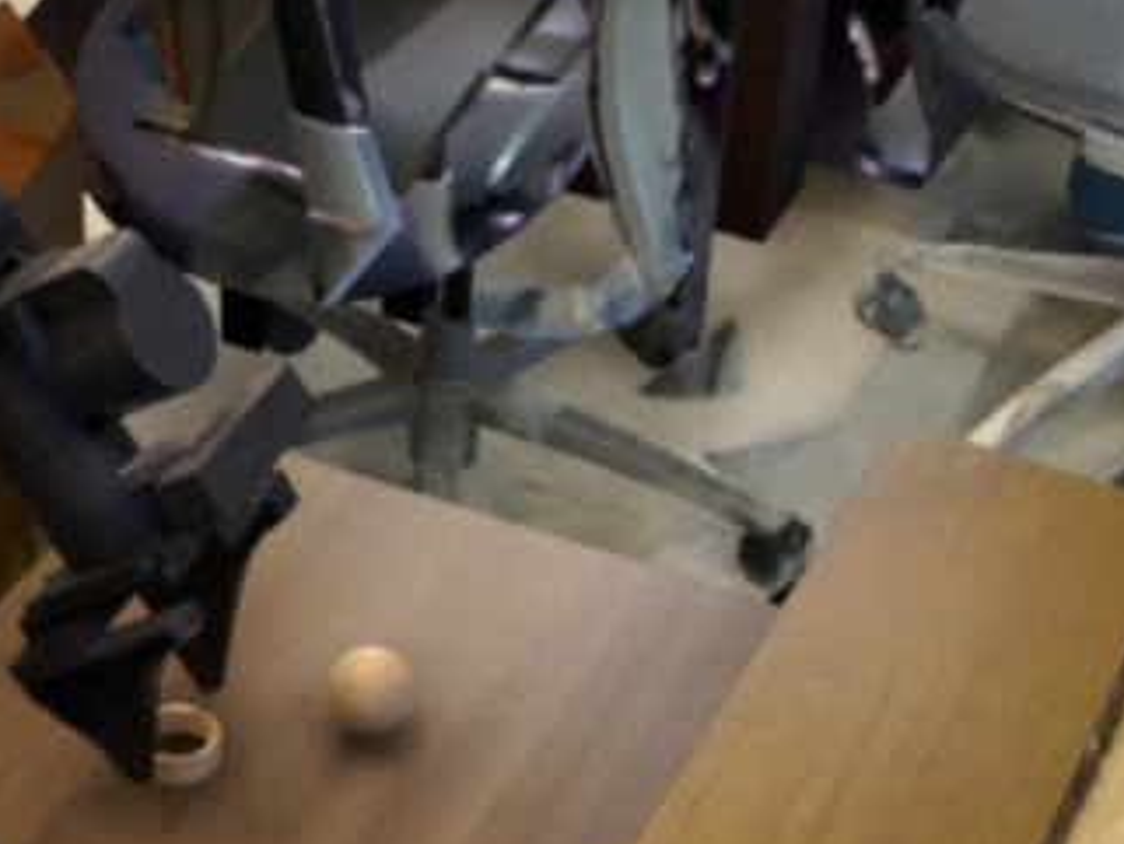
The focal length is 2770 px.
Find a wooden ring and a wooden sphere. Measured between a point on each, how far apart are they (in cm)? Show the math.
Wooden ring: at (208, 754), depth ≈ 128.7 cm
Wooden sphere: at (376, 691), depth ≈ 129.9 cm
Offset in the image plane ≈ 8.3 cm
Depth offset = 129.9 - 128.7 = 1.2 cm
Distance = √(offset in the image plane² + depth offset²) = √(8.3² + 1.2²) = 8.4 cm
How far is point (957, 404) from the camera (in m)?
2.821
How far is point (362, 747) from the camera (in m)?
1.319
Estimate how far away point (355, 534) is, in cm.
144.9
